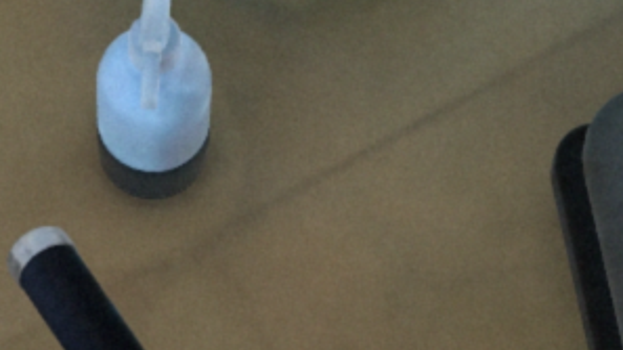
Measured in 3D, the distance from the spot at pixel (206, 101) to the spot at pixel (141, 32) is 0.12m.
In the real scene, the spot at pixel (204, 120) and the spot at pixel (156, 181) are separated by 0.07m, point to point.
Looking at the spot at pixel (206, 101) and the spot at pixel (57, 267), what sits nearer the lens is the spot at pixel (57, 267).
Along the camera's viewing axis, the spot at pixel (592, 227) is 2.40m out.
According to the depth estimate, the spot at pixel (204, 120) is 2.43m from the camera.
